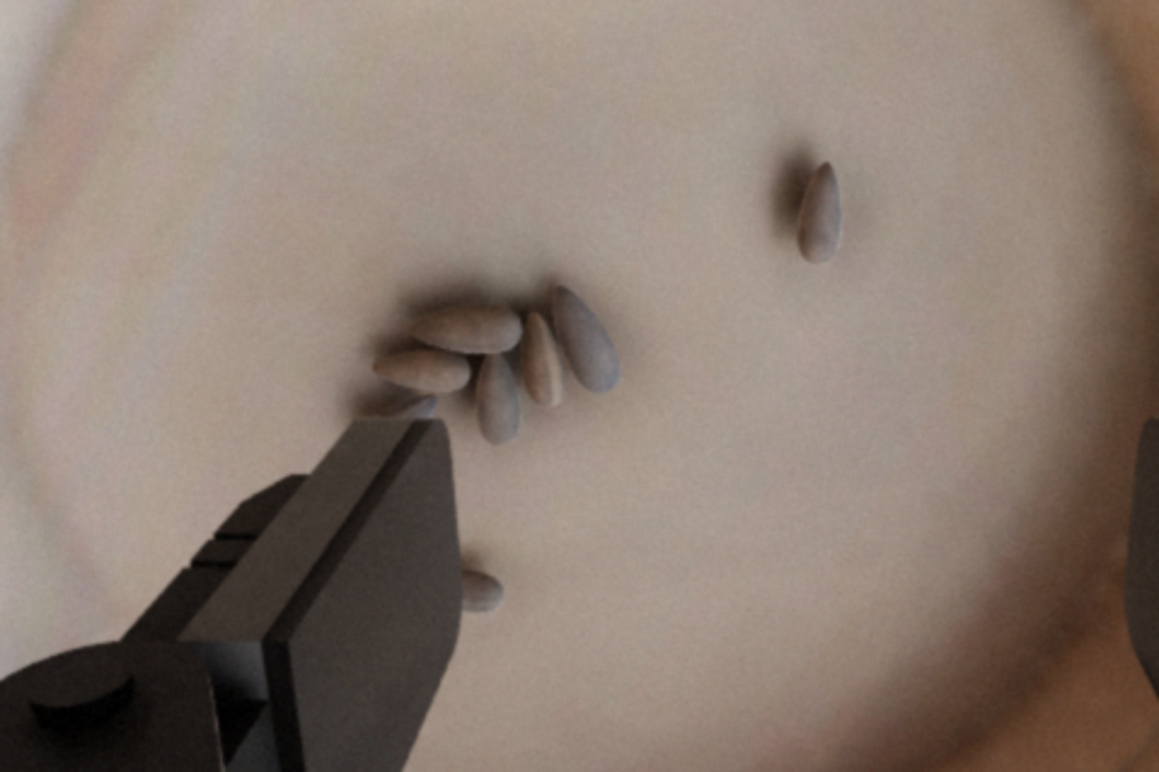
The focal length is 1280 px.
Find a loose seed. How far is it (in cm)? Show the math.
Pixel: (811, 221)
Edge pixels: (819, 166), (819, 263)
Size in pixels = 263 - 166 = 97 px
Actual size ≈ 1.3 cm
Distance = focal length * actual size / size in pixels = 1280 * 1.3 / 97 = 17.2 cm
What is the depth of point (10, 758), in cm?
6.3
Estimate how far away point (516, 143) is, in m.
0.171
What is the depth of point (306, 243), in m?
0.175
